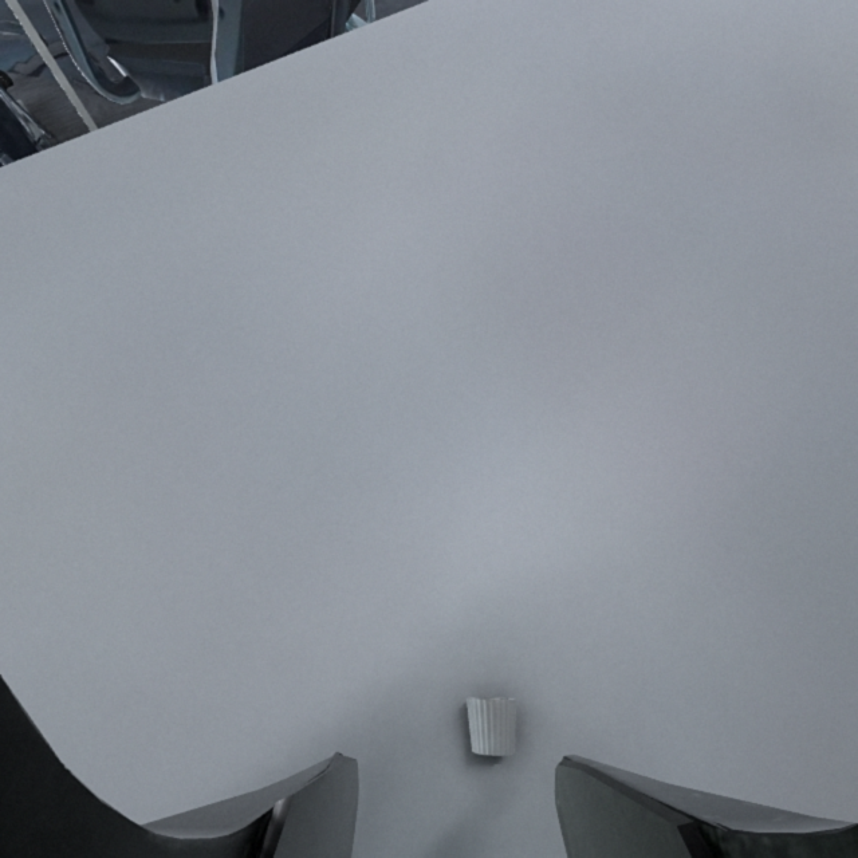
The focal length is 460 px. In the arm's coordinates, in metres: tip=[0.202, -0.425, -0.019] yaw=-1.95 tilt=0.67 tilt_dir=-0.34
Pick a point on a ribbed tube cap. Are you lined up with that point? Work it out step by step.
Ribbed tube cap: pixel (485, 719)
Where the gripper would land, going straight down: (450, 715)
Offset right in the image ≈ 0.011 m
Offset up in the image ≈ 0.000 m
Image right, in the arm's axes = (cos(yaw), sin(yaw)) = (cos(-1.95), sin(-1.95)) = (-0.370, -0.929)
Image up, in the arm's axes = (-sin(yaw), cos(yaw)) = (0.929, -0.370)
Move = offset right × image right + offset up × image up = 0.011 × (-0.370, -0.929) + 0.000 × (0.929, -0.370) = (-0.004, -0.010) m
New position = tip + move = (0.202, -0.425) + (-0.004, -0.010) = (0.198, -0.435) m
Length of the move = √((-0.004)² + (-0.010)²) = 0.011 m
Lined up (within 0.02 m)? 0.011 < 0.02, so yes
